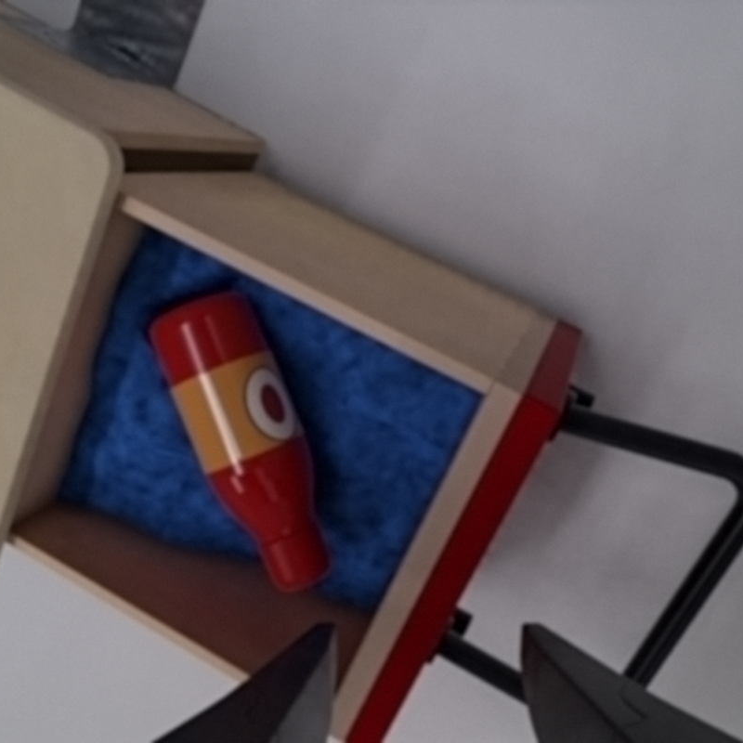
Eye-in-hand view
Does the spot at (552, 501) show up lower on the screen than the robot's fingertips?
No.
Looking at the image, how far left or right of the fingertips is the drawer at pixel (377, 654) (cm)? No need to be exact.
Left by 1 cm.
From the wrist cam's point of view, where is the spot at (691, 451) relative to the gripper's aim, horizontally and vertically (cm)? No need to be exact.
Right by 7 cm, then up by 3 cm.
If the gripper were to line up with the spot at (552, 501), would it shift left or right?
Right.
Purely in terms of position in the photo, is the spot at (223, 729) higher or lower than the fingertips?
Lower.
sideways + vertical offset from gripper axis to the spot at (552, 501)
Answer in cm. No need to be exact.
Right by 5 cm, then down by 2 cm.
